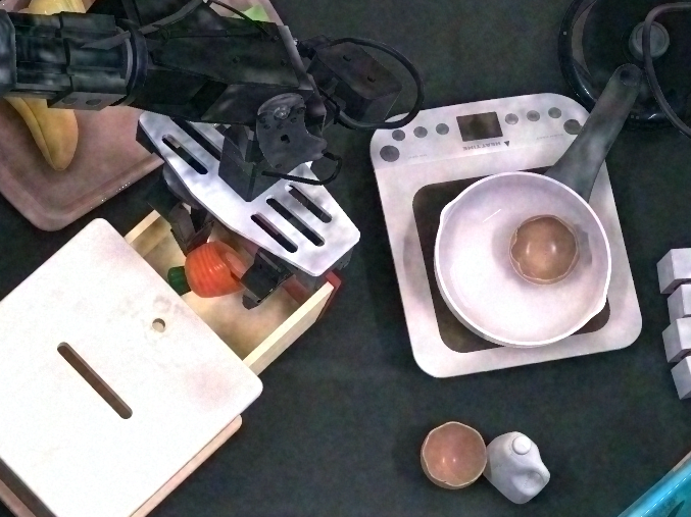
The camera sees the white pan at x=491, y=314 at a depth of 1.82 m.
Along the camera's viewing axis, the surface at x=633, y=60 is 1.90 m out.
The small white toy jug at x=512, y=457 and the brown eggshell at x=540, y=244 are 0.15 m apart.
